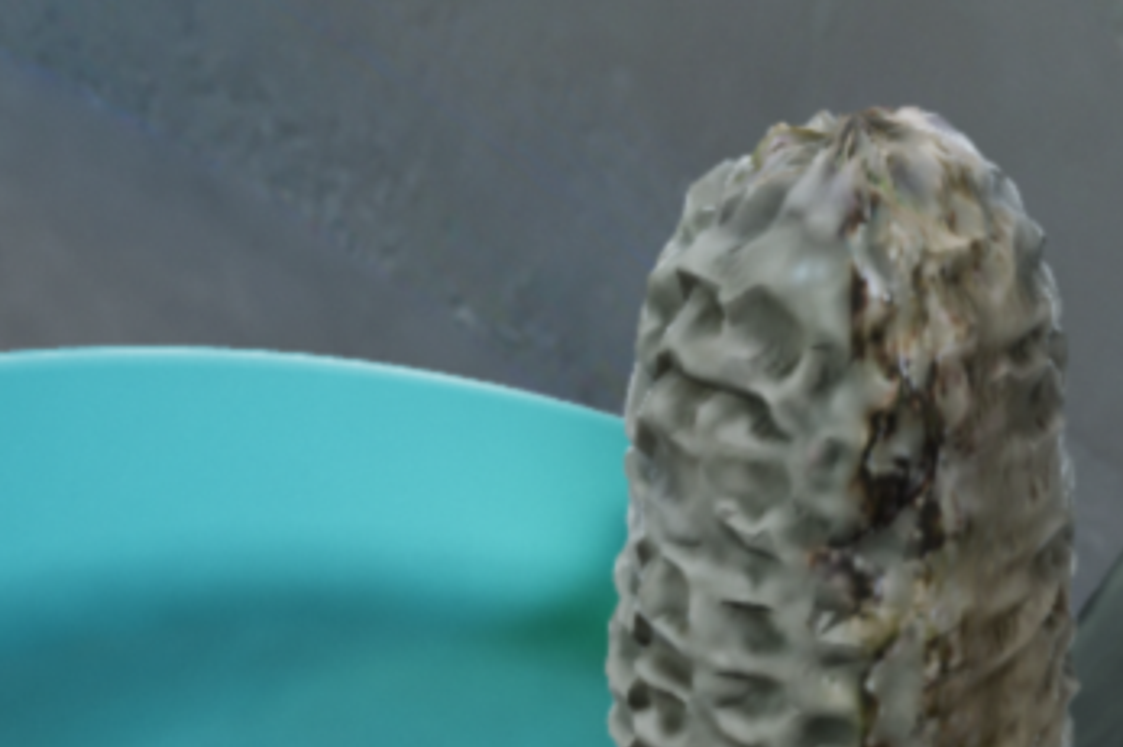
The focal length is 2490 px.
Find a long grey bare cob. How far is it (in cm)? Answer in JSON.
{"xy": [817, 544], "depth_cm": 12.7}
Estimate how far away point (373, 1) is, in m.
0.562
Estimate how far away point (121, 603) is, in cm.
28.1
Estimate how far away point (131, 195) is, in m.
0.493
